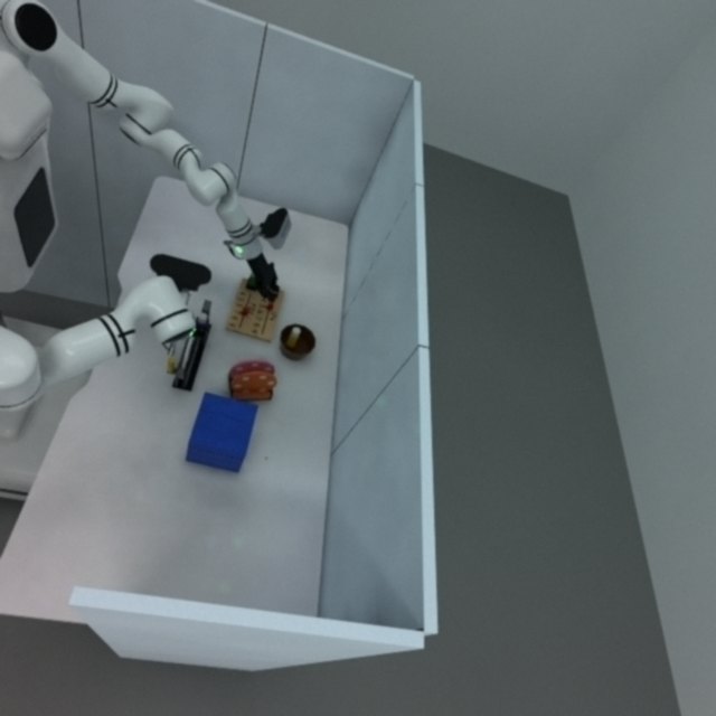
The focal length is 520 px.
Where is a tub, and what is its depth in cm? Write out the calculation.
Pixel: (303, 345)
Endpoints: (282, 330), (309, 353)
Apparent size = sqrt((309 - 282)**2 + (353 - 330)**2) = 35 px
Actual size ~ 9.3 cm
Depth = focal length * actual size / apparent size = 520 * 9.3 / 35 = 138.2 cm
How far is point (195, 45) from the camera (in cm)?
121.5
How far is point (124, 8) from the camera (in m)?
1.15
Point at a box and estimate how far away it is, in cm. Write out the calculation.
Pixel: (219, 426)
Endpoints: (212, 467), (229, 398)
Apparent size = sqrt((229 - 212)**2 + (467 - 398)**2) = 71 px
Actual size ~ 15.7 cm
Depth = focal length * actual size / apparent size = 520 * 15.7 / 71 = 115.0 cm
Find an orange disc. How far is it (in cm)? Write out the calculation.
Pixel: (243, 382)
Endpoints: (231, 382), (277, 382)
Apparent size = 277 - 231 = 46 px
Actual size ~ 10.3 cm
Depth = focal length * actual size / apparent size = 520 * 10.3 / 46 = 116.4 cm
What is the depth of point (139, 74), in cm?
127.6
